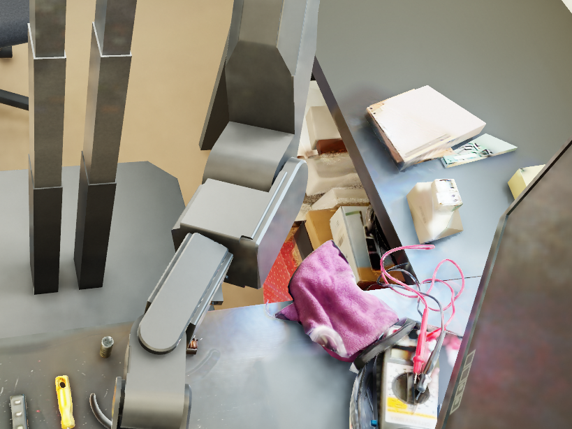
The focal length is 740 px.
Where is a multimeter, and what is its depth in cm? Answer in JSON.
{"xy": [418, 381], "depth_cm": 90.1}
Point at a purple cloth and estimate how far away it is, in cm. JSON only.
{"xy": [330, 323], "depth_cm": 93.9}
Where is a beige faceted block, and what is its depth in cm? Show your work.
Position in the image: (430, 223)
Edges: (427, 182), (445, 236)
Size in the image = sqrt((445 - 427)**2 + (236 - 182)**2) = 57 px
Physical size ~ 9.0 cm
Depth = focal length * physical size / size in the image = 740 * 9.0 / 57 = 116.8 cm
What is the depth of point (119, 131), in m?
1.18
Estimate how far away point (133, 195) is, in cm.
172.5
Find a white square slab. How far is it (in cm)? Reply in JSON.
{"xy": [406, 129], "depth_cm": 120.1}
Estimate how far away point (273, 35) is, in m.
0.79
